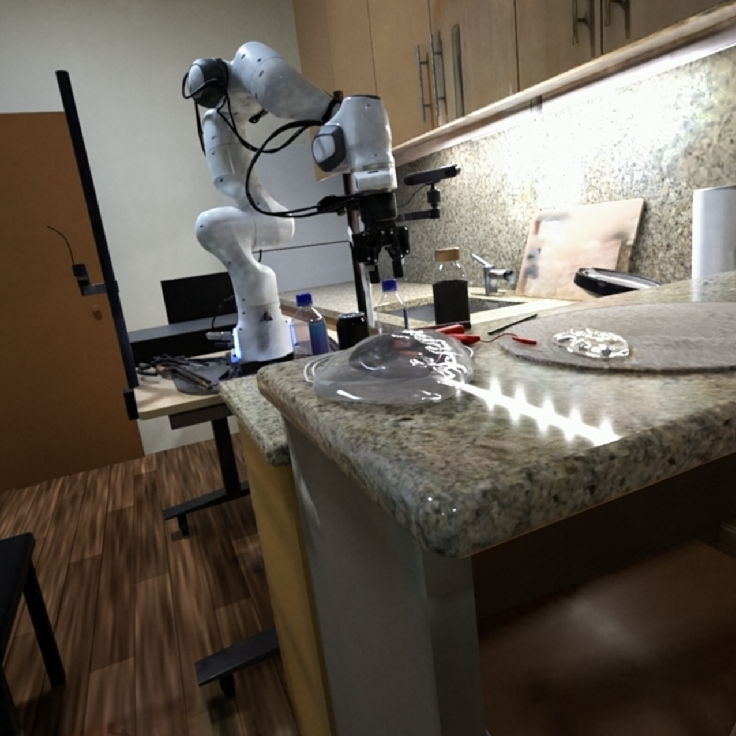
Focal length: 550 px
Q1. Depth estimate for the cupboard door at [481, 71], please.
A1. 5.2 feet

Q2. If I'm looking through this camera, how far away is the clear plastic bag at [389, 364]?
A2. 1.9 feet

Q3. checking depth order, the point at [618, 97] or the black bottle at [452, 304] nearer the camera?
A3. the black bottle at [452, 304]

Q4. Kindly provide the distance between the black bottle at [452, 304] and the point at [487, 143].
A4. 4.2 feet

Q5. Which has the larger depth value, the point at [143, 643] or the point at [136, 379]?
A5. the point at [143, 643]

